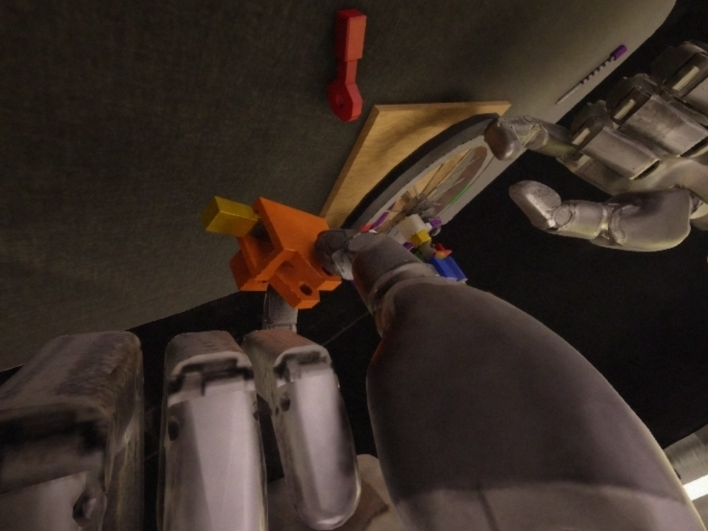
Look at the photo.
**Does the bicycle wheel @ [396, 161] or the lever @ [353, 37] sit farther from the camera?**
The bicycle wheel

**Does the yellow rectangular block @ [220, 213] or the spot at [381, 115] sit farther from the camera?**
The spot at [381, 115]

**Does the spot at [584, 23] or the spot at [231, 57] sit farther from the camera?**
The spot at [584, 23]

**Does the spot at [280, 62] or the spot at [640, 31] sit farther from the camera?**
The spot at [640, 31]

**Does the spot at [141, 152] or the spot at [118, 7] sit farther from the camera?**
The spot at [141, 152]

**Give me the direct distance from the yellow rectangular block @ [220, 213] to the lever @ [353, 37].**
12.8 cm

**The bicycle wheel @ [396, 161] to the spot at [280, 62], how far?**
19.6 cm

